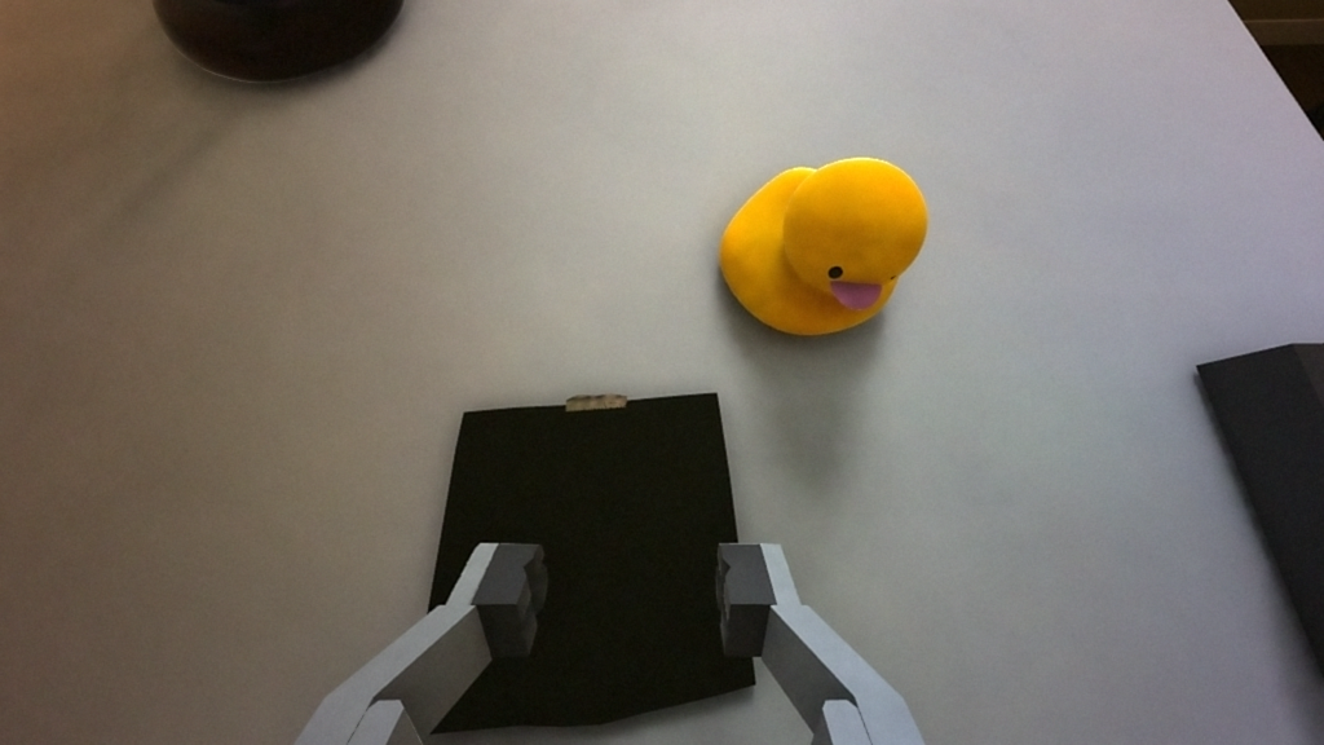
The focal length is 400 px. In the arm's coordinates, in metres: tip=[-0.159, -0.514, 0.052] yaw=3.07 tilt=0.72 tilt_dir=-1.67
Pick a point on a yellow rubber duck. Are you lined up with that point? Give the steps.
Yellow rubber duck: at (798, 239)
Where the gripper would land if lowered vertically: (636, 539)
Gap right in the picture ~ 0.050 m
Gap up in the picture ~ 0.091 m
Picture right, in the arm's axes = (cos(yaw), sin(yaw)) = (cos(3.07), sin(3.07)) = (-0.997, 0.072)
Picture up, in the arm's axes = (-sin(yaw), cos(yaw)) = (-0.072, -0.997)
Move = gap right * picture right + gap up * picture up = 0.050 * (-0.997, 0.072) + 0.091 * (-0.072, -0.997) = (-0.056, -0.087) m
New position = tip + move = (-0.159, -0.514) + (-0.056, -0.087) = (-0.215, -0.601) m
Distance to move = sqrt((-0.056)**2 + (-0.087)**2) = 0.103 m
Lined up (within 0.02 m)? 0.103 >= 0.02, so no
